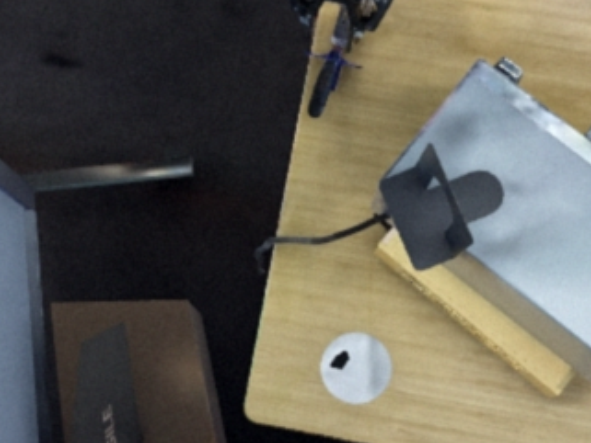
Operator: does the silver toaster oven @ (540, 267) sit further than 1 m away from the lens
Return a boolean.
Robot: true
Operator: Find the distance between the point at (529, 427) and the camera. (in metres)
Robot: 1.76 m
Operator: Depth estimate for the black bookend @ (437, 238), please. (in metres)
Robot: 1.56 m
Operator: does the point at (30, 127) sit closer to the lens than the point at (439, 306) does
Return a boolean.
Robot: false
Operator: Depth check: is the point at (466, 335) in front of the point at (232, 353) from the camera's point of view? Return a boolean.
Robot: true
